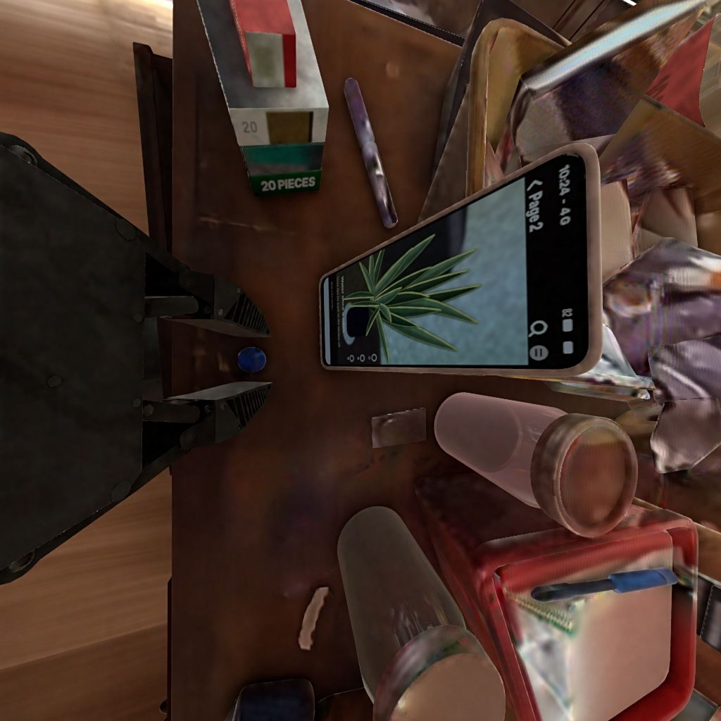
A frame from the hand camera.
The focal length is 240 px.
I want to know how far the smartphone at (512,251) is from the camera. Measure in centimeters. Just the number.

9.1

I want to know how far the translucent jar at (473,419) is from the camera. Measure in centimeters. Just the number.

18.2

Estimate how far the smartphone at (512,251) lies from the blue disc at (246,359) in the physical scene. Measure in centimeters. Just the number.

17.8

